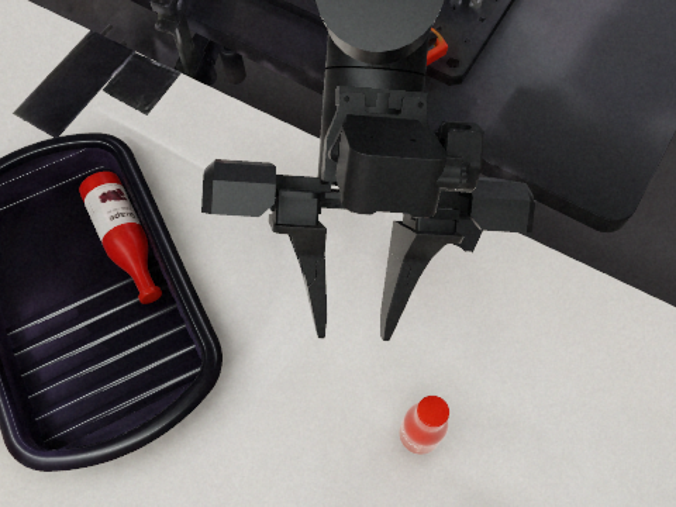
- 3D dist the red bottle located at (133,252) to the spot at pixel (638,220): 1132 millimeters.
- depth reading for the red bottle located at (133,252): 532 millimeters.
- the spot at pixel (609,485) camera distance: 493 millimeters.
- the spot at pixel (533,234) depth (from camera): 1396 millimeters.
- camera-to-spot at pixel (42,411) distance: 510 millimeters.
